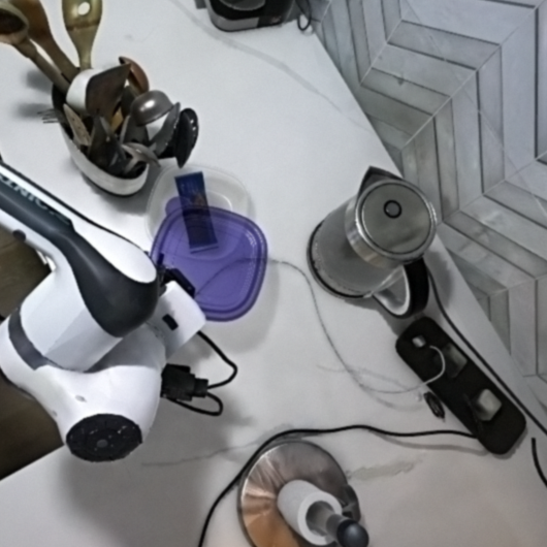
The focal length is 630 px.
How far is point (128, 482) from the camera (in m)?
0.93
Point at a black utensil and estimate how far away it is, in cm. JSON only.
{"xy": [183, 148], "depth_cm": 84.6}
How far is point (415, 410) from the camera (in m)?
1.05
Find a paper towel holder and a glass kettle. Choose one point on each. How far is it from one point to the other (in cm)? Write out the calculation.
Paper towel holder: pixel (274, 518), depth: about 93.4 cm
Glass kettle: pixel (385, 251), depth: about 88.4 cm
Difference in the image plane: about 43.1 cm
Depth difference = 93.4 - 88.4 = 5.0 cm
Straight-line distance = sqrt(difference in the image plane^2 + depth difference^2) = sqrt(43.1^2 + 5.0^2) = 43.4 cm
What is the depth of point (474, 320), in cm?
112.3
